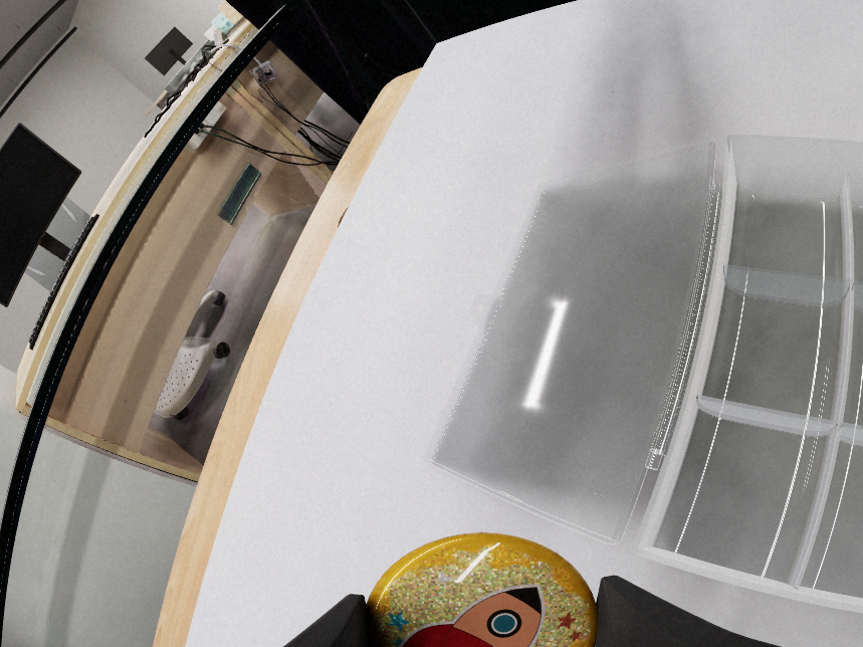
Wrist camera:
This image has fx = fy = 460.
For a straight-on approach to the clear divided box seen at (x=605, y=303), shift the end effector six centimetres to the right and four centimetres up.
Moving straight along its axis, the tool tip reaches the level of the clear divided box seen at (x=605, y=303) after thirteen centimetres.
